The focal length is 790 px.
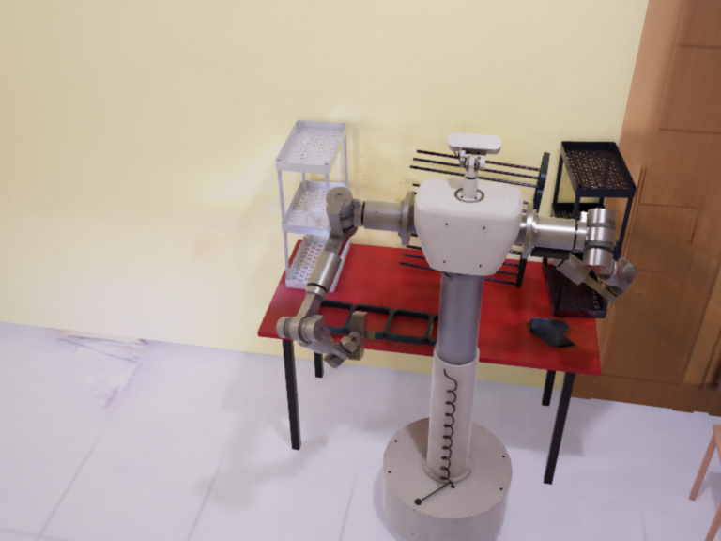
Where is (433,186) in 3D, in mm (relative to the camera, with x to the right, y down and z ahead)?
(223, -258, 2416)

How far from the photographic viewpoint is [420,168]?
302.3 cm

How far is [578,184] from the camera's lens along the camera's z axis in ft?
9.275

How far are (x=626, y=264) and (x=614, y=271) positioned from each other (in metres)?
0.242

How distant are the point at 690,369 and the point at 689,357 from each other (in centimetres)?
7.1

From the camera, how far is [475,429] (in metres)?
3.251

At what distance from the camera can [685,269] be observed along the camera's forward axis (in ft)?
10.676

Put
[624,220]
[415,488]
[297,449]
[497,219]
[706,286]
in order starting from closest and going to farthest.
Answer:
[497,219] → [624,220] → [415,488] → [706,286] → [297,449]

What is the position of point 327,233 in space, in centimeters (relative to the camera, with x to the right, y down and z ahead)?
(-13.0, -14.4, 306.5)

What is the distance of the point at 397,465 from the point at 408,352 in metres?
0.481

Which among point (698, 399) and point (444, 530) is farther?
point (698, 399)

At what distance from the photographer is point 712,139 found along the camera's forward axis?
290.8cm

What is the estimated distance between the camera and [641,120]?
9.540 ft

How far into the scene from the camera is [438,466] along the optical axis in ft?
9.887

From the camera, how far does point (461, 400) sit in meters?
2.789

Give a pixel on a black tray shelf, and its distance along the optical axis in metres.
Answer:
[608, 146], 3.024 metres

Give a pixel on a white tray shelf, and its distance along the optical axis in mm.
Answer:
(314,127), 3194 mm

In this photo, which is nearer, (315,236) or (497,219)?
(497,219)

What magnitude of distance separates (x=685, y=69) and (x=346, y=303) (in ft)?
4.954
